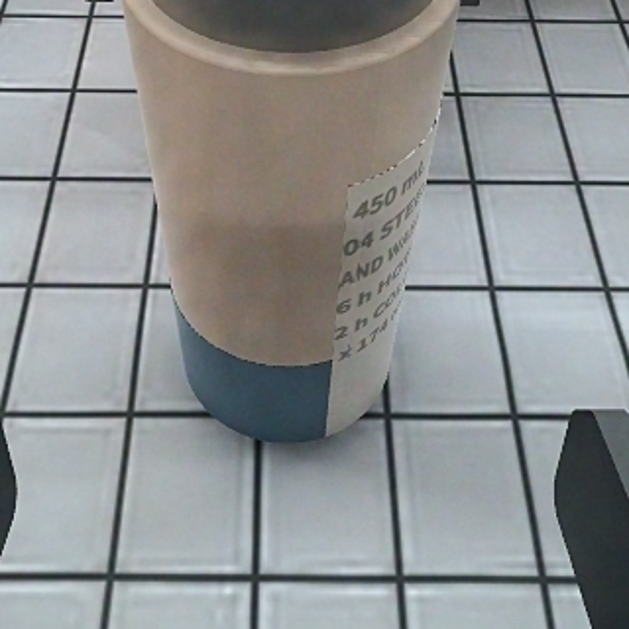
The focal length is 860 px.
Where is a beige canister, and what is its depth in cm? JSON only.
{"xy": [258, 87], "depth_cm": 14.3}
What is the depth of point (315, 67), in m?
0.140
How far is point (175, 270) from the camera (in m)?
0.208
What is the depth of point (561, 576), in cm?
22.9
